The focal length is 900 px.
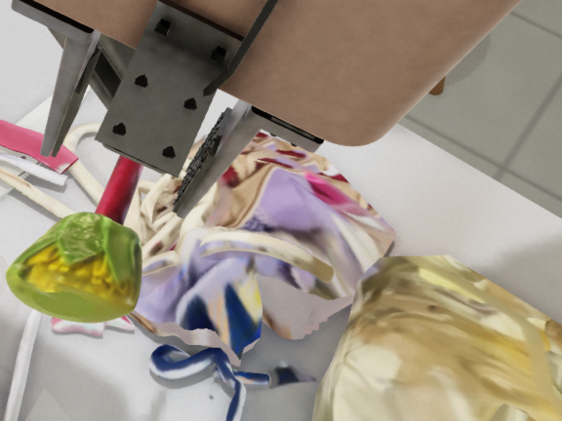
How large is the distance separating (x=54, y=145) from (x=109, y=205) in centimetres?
3.7

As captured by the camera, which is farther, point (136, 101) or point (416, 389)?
point (416, 389)

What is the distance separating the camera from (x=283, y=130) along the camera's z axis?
30.4cm

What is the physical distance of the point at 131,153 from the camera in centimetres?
26.5

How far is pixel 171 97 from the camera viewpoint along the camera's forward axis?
10.59 inches

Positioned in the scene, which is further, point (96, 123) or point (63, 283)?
point (96, 123)

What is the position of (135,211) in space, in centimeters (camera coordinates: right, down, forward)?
(-10.2, 0.1, 62.8)

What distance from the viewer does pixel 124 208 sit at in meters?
0.388

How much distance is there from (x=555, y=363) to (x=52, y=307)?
1.194ft

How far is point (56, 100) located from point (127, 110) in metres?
0.077

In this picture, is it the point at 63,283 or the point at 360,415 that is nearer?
the point at 63,283

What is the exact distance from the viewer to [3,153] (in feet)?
2.187

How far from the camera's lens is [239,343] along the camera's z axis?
590 millimetres

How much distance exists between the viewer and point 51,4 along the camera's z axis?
0.272 meters

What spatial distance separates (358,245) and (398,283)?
41mm

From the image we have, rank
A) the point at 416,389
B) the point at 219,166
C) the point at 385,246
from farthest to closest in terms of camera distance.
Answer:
the point at 385,246
the point at 416,389
the point at 219,166

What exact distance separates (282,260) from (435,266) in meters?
0.126

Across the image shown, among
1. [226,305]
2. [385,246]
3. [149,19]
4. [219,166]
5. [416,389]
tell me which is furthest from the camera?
[385,246]

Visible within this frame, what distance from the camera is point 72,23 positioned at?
0.942 ft

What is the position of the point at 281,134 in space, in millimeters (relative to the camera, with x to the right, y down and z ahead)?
(0, -26, 306)

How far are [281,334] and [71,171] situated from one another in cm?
20.3

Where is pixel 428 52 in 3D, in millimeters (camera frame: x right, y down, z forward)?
(41, -44, 251)

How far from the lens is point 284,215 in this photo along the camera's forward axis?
59.7cm
